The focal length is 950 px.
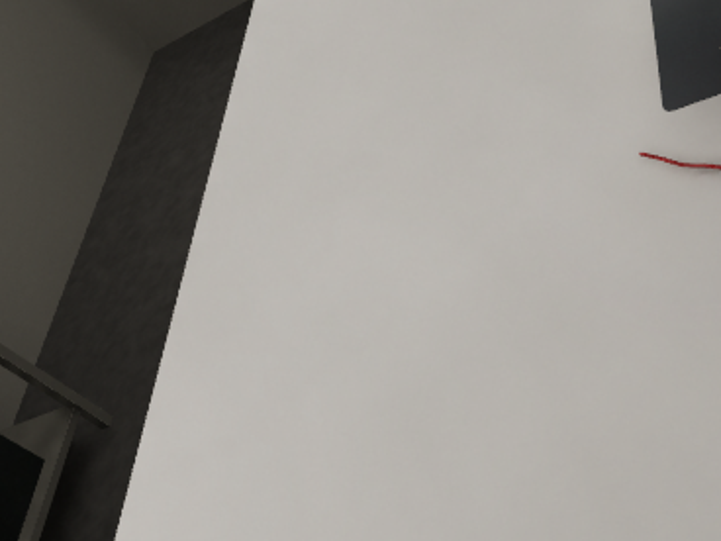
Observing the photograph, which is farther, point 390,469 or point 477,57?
point 477,57

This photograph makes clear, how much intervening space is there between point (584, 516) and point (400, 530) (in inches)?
6.81

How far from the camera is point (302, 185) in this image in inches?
49.27

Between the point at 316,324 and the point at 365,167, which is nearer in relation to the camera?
the point at 316,324

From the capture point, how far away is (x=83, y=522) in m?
2.31

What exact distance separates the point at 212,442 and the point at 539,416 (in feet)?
1.30

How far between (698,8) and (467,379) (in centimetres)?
48.0

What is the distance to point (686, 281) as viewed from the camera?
2.617ft

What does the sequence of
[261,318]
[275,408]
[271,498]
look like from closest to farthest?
[271,498] → [275,408] → [261,318]

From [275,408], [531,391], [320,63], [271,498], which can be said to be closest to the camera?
[531,391]

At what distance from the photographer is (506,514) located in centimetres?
76.9

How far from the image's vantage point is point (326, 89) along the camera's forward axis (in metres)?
1.37

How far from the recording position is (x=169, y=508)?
1022mm

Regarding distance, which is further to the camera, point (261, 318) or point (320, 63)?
point (320, 63)

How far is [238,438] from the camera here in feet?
3.36

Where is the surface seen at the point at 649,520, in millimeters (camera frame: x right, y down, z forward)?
(214, 185, 691)

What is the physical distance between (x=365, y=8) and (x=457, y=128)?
412 mm

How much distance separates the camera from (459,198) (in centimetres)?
104.5

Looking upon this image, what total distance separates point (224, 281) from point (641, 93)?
1.851ft

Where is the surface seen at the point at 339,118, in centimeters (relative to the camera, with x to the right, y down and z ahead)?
(-2.7, -20.7, 129.8)

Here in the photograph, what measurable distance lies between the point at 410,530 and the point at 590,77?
0.53 m

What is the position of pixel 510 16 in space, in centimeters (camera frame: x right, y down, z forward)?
(19.2, -32.6, 120.4)

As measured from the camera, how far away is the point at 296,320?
1.09 meters
